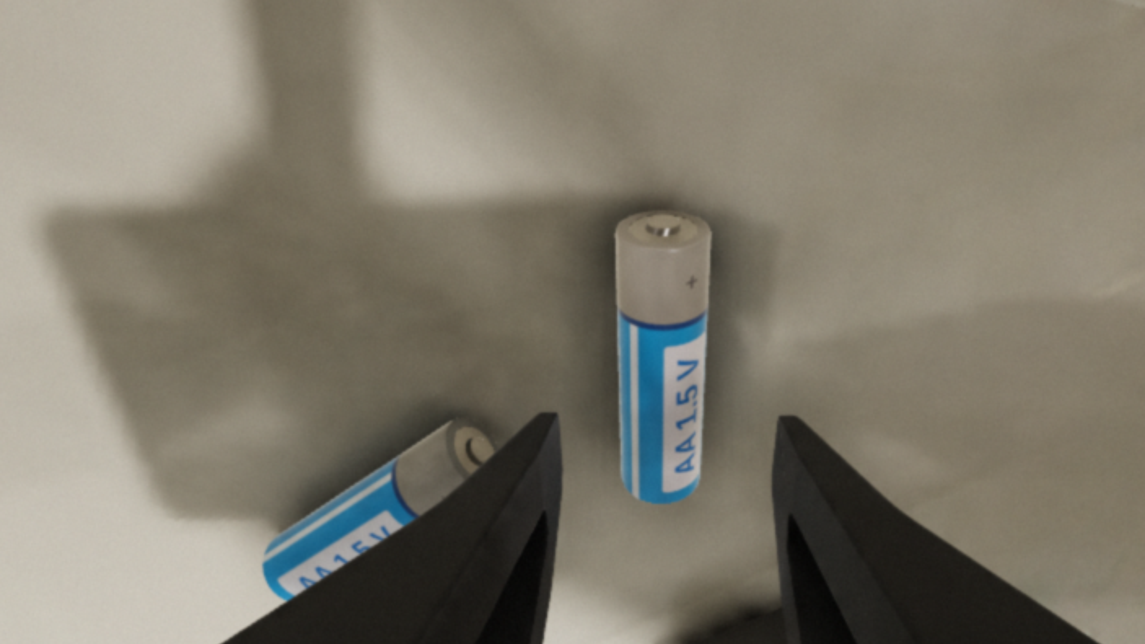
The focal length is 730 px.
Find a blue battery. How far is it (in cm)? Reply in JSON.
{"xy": [657, 323], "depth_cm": 10.8}
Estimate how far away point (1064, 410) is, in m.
0.134
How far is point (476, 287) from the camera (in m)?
0.121
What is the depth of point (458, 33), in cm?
10.2
